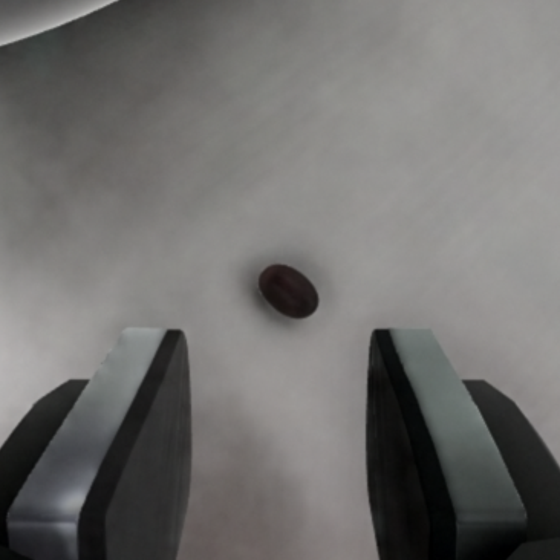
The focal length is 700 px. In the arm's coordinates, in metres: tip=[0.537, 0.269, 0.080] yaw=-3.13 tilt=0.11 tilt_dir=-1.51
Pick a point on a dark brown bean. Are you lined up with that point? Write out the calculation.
Dark brown bean: pixel (282, 279)
Spot straight below the gripper: (277, 317)
Offset right in the picture ≈ 0.000 m
Offset up in the picture ≈ 0.008 m
Picture right, in the arm's axes = (cos(yaw), sin(yaw)) = (cos(-3.13), sin(-3.13)) = (-1.000, -0.012)
Picture up, in the arm's axes = (-sin(yaw), cos(yaw)) = (0.012, -1.000)
Move = offset right × picture right + offset up × picture up = 0.000 × (-1.000, -0.012) + 0.008 × (0.012, -1.000) = (0.000, -0.008) m
Goal = tip + move = (0.537, 0.269) + (0.000, -0.008) = (0.537, 0.261) m
Length of the move = √(0.000² + (-0.008)²) = 0.008 m
Lined up (within 0.02 m)? 0.008 < 0.02, so yes
